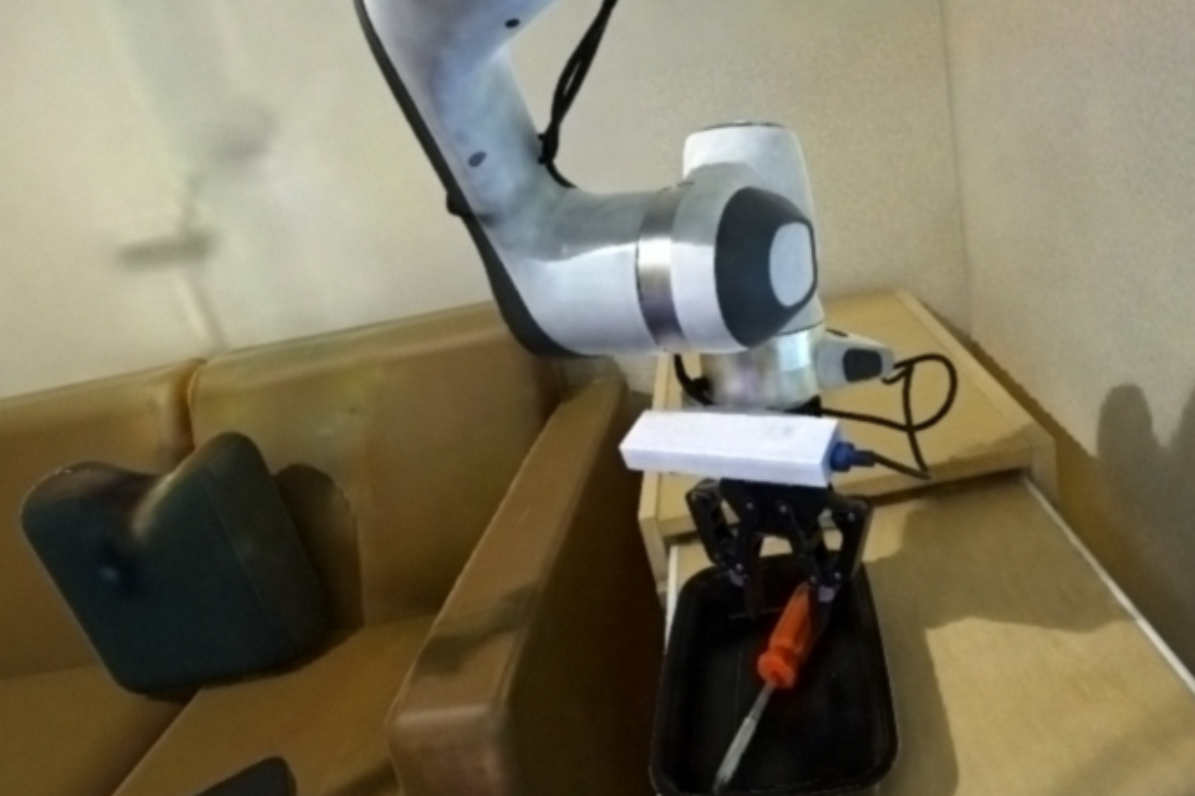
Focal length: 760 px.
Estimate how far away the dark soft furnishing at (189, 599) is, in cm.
105.1
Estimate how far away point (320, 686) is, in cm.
103.9
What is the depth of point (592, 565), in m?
0.855
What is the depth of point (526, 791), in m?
0.617
